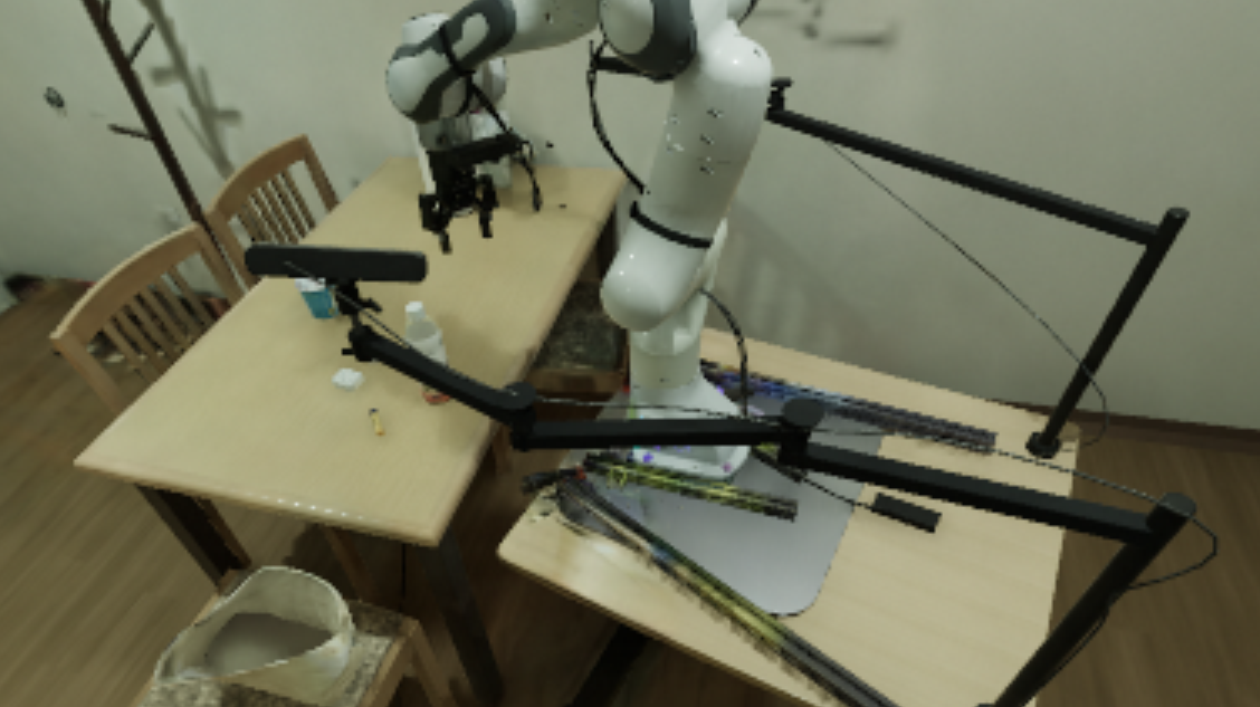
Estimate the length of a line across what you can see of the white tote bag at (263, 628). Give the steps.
True size ≈ 21.5 cm
Edge pixels: (256, 689), (271, 566)
Apparent size = √((271 - 256)² + (689 - 566)²) = 124 px
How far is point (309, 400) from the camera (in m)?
1.411
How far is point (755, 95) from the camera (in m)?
0.766
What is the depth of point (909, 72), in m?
1.660
